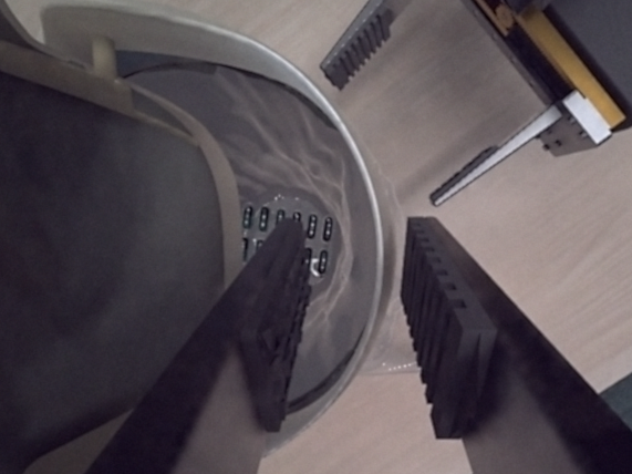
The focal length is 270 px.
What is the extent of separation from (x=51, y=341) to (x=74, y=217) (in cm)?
2.8

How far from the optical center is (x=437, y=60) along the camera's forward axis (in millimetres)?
220

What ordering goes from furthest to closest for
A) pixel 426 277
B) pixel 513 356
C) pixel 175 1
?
pixel 175 1 → pixel 426 277 → pixel 513 356

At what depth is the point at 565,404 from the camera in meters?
0.021

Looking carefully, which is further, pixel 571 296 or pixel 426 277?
pixel 571 296

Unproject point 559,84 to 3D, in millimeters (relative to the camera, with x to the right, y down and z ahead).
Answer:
(119, -72, 122)

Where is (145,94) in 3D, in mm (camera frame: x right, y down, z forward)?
(-43, -37, 83)

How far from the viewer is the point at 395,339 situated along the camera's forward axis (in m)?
0.221

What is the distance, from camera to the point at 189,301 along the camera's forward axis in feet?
0.327

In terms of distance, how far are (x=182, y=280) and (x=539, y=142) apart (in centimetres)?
26.8

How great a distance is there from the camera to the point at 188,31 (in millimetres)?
62

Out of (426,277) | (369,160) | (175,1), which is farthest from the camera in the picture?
(175,1)

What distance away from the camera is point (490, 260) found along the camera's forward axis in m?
0.210

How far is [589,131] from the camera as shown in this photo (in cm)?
10.4

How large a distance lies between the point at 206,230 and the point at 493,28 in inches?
6.48

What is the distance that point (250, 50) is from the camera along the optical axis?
0.221 feet

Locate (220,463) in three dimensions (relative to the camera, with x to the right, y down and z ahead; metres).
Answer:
(-0.010, 0.024, 0.029)

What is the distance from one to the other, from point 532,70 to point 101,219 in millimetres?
186

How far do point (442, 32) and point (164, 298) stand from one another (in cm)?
26.8

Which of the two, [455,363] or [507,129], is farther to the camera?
[507,129]

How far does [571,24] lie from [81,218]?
0.175 metres

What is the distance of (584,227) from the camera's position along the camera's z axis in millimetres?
199

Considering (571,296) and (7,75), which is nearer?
(7,75)
